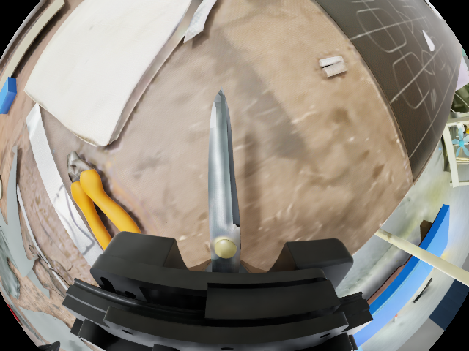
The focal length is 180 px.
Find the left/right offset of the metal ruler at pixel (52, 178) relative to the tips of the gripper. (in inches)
9.8 left
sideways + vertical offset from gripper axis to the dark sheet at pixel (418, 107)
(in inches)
14.1 right, 6.7 up
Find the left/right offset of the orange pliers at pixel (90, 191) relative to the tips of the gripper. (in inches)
5.9 left
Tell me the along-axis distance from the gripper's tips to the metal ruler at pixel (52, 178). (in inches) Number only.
1.9
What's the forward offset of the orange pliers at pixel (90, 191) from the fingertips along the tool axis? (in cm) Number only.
3.4
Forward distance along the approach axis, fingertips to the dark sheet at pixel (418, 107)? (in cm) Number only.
11.7
